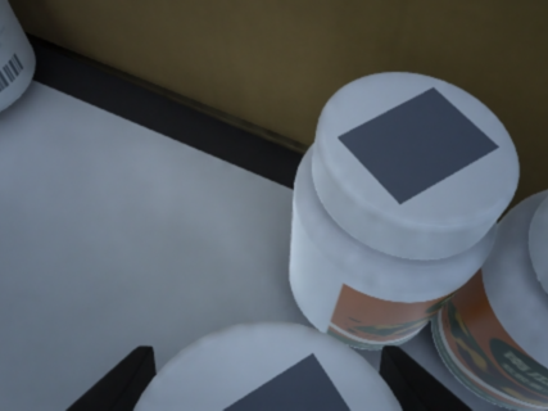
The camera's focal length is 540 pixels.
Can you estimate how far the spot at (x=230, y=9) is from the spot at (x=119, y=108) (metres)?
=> roughly 0.077 metres
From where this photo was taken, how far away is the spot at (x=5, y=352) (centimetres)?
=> The camera is 16.6 centimetres from the spot at (x=5, y=352).
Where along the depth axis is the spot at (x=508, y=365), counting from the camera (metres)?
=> Somewhere near 0.125 metres.
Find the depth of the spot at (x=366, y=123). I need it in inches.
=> Approximately 4.1 inches.
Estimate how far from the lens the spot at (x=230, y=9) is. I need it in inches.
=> Roughly 6.3 inches from the viewpoint.
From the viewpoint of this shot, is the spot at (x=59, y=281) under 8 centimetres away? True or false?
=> false
